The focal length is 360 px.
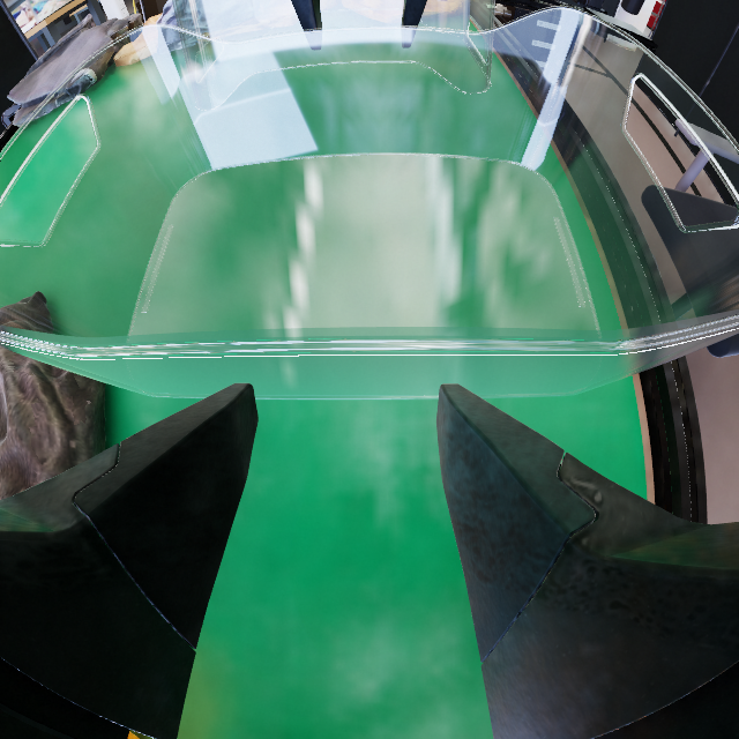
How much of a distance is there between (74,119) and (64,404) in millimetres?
413

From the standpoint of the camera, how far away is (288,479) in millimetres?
135

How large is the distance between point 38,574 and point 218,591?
0.413 ft

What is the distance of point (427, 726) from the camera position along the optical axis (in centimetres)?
9.8

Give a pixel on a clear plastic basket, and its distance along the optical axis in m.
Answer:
(266, 177), 0.184 m

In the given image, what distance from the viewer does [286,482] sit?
13.5 centimetres

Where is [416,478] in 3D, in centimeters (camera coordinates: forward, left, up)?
(13.4, -1.8, -4.2)

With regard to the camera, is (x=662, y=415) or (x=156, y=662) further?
(x=662, y=415)

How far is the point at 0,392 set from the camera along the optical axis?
11.2 centimetres

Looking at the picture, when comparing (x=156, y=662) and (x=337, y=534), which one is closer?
(x=156, y=662)

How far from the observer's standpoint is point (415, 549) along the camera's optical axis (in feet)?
0.412

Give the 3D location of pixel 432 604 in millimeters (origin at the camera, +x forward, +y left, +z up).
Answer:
(118, -24, -90)

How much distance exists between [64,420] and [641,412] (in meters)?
0.264

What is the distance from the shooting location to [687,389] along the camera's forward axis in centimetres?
12.4

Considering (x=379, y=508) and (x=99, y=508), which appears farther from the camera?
(x=379, y=508)

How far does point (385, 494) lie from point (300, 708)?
10.3 centimetres

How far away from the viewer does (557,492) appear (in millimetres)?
36

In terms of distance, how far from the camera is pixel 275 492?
134 mm
